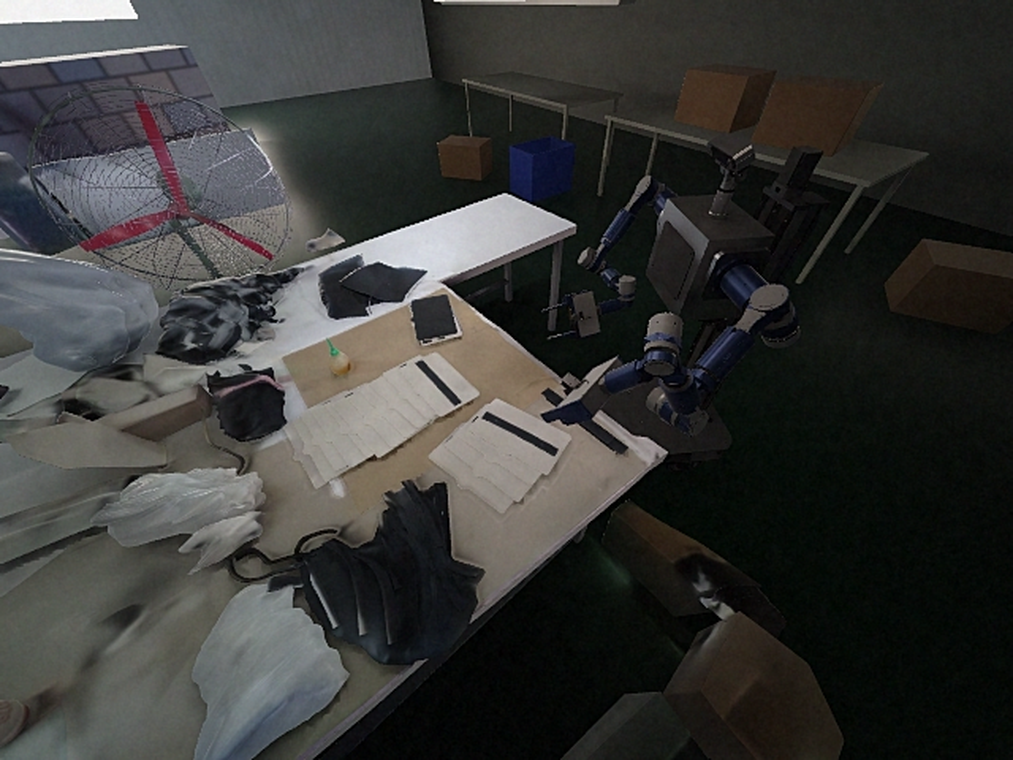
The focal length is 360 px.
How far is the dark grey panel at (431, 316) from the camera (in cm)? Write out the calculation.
Actual size ≈ 16.8 cm
Endpoints: (411, 321), (452, 313)
Size in pixels = sqrt((452 - 411)^2 + (321 - 313)^2) = 42 px
Depth = focal length * actual size / size in pixels = 360 * 16.8 / 42 = 144.0 cm
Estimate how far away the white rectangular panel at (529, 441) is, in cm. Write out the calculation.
Actual size ≈ 27.7 cm
Endpoints: (479, 416), (559, 456)
Size in pixels = sqrt((559 - 479)^2 + (456 - 416)^2) = 89 px
Depth = focal length * actual size / size in pixels = 360 * 27.7 / 89 = 112.0 cm
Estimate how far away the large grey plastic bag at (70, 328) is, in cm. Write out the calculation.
Actual size ≈ 39.1 cm
Endpoints: (63, 368), (82, 261)
Size in pixels = sqrt((82 - 63)^2 + (368 - 261)^2) = 109 px
Depth = focal length * actual size / size in pixels = 360 * 39.1 / 109 = 129.1 cm
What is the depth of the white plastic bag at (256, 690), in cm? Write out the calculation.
Actual size ≈ 24.8 cm
Endpoints: (213, 628), (285, 732)
Size in pixels = sqrt((285 - 213)^2 + (732 - 628)^2) = 126 px
Depth = focal length * actual size / size in pixels = 360 * 24.8 / 126 = 70.9 cm
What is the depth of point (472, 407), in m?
1.165
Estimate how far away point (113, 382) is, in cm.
123.4
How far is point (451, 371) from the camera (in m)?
1.273
